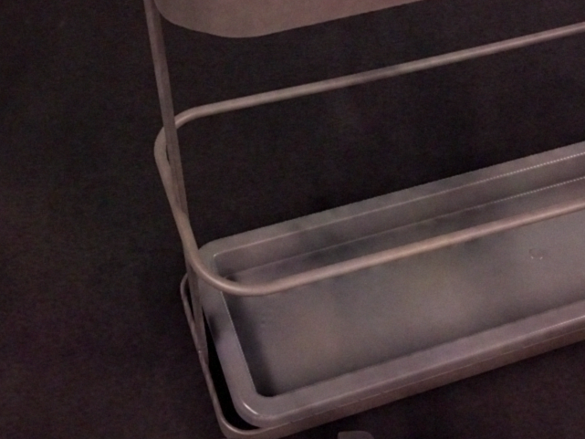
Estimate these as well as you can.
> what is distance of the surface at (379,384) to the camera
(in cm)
22 cm
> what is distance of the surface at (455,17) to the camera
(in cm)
36 cm
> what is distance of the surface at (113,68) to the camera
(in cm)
34 cm
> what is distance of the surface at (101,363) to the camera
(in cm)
24 cm
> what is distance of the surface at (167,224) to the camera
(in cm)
28 cm
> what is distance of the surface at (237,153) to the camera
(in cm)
30 cm
